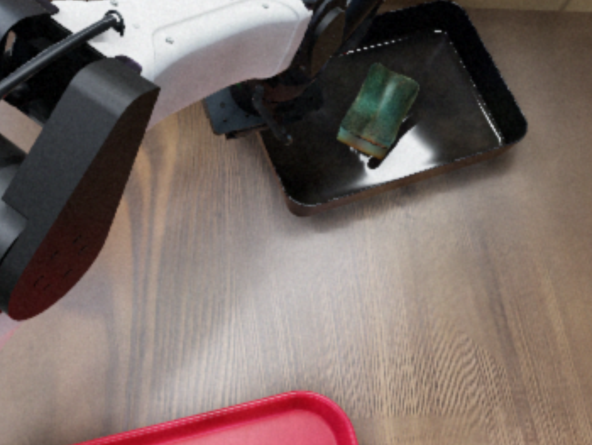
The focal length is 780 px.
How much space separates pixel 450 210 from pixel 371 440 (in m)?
0.244

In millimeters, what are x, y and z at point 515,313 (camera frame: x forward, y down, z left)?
(747, 88, -211)

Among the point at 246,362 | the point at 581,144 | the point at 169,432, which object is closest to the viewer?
the point at 169,432

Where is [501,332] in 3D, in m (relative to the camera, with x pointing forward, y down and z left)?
(0.737, 0.104, -0.196)

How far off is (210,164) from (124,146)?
434 millimetres

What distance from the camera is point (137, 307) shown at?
0.704 meters

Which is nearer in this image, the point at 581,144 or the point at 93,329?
the point at 93,329

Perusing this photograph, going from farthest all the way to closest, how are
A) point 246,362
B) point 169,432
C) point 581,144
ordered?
point 581,144 > point 246,362 > point 169,432

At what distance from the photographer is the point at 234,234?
74.4cm

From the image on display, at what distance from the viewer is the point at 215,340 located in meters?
0.701

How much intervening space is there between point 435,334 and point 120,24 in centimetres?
47.1

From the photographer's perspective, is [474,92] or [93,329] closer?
[93,329]

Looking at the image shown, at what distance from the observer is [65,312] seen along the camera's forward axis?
695mm

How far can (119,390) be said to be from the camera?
26.52 inches

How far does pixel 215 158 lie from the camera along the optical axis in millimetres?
774

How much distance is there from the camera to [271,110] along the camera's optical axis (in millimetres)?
647

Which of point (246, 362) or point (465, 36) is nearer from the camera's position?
point (246, 362)

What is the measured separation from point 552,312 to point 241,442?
324 millimetres

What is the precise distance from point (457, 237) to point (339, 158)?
0.468 feet

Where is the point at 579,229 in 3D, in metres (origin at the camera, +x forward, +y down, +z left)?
(0.793, 0.007, -0.292)

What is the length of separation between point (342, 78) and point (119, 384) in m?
0.383

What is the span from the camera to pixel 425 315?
0.735 meters

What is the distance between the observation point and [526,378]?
28.43 inches
